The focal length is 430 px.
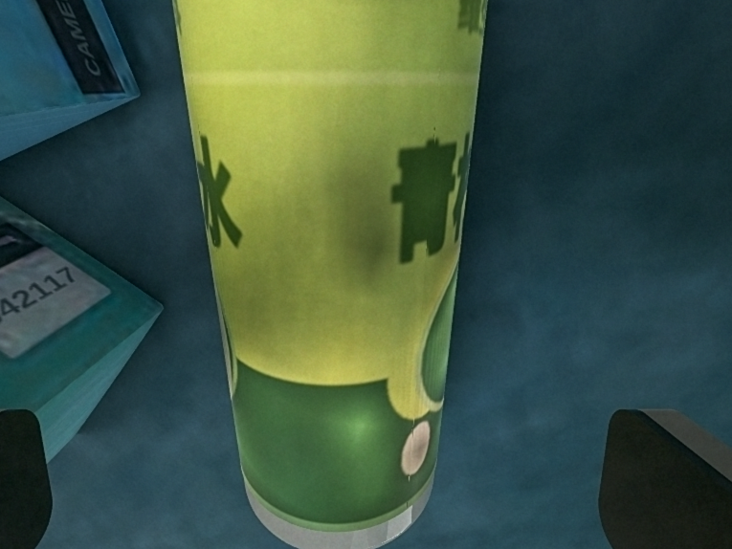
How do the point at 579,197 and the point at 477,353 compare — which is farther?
the point at 477,353

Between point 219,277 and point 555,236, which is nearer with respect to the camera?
point 219,277

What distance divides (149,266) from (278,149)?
10.6 centimetres

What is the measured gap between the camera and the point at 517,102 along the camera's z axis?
0.388 feet

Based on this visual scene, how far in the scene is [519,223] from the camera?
13.2 cm

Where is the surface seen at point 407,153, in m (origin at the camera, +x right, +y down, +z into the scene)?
(0.007, -0.020, 0.072)

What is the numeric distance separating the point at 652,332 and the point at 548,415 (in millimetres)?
46

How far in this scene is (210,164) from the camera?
78 millimetres

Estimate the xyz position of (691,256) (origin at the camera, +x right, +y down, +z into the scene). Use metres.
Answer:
(0.097, -0.005, 0.130)

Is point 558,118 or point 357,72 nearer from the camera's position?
point 357,72

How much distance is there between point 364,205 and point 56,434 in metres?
0.149

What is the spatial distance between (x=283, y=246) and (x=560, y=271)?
97 millimetres

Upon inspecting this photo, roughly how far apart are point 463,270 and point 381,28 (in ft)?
0.293

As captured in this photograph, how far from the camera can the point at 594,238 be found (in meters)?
0.131

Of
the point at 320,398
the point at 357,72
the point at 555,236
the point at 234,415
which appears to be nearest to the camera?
the point at 357,72

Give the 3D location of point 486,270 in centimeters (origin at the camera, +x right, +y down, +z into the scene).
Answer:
(3.9, -0.1, 13.9)

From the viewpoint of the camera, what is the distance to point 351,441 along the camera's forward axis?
9.5cm

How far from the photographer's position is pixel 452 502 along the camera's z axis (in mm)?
184

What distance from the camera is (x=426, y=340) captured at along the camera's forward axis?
93mm

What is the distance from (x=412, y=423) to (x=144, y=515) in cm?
18.7

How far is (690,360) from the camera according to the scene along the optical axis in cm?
14.4

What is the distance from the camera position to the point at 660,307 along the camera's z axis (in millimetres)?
138

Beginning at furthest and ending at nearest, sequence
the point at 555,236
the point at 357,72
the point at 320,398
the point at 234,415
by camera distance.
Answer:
the point at 555,236, the point at 234,415, the point at 320,398, the point at 357,72
